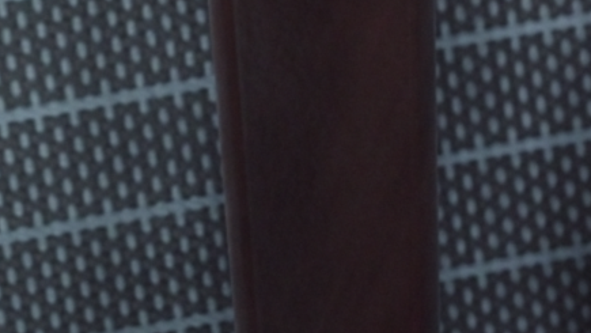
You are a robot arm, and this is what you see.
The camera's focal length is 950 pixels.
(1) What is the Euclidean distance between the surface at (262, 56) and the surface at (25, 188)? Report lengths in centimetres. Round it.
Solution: 5
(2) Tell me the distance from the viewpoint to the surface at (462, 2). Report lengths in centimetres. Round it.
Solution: 10
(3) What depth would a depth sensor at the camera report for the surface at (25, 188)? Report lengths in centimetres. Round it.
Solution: 10
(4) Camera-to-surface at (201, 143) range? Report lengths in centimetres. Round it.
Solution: 10
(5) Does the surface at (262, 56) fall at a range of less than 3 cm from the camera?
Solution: no
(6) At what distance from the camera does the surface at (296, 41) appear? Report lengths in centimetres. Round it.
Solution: 6
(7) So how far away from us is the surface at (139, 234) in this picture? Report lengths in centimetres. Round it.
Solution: 10
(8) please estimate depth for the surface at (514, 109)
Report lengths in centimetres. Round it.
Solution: 10
